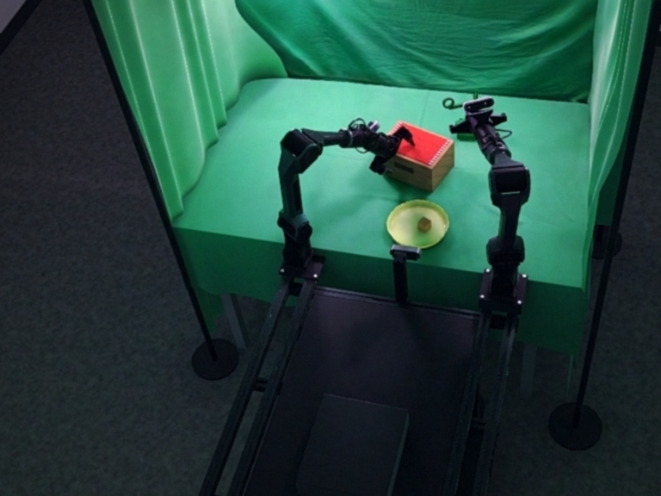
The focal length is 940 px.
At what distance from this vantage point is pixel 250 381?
2.588 meters

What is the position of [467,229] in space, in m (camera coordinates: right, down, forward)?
(0.410, -0.055, 2.805)

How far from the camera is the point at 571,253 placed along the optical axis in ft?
8.887

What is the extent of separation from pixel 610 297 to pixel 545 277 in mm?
950

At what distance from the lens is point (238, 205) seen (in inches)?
116.73

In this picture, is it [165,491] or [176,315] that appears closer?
[165,491]

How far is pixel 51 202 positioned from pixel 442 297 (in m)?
2.059

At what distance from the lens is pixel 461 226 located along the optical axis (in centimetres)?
281.5

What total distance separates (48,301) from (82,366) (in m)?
0.371

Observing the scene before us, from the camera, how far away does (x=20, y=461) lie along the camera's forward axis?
10.873ft

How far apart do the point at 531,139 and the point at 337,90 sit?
0.696 meters

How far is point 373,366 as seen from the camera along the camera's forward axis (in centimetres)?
260.7

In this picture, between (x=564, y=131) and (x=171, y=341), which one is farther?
(x=171, y=341)

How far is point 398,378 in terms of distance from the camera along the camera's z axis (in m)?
2.575

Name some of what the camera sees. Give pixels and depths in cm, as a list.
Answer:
- cream yellow plate (398,230): 282.8 cm
- box (436,170): 286.9 cm

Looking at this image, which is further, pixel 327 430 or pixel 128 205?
pixel 128 205

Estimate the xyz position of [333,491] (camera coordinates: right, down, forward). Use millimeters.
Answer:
(7, 598, 2312)

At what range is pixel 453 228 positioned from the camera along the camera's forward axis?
281.2 centimetres
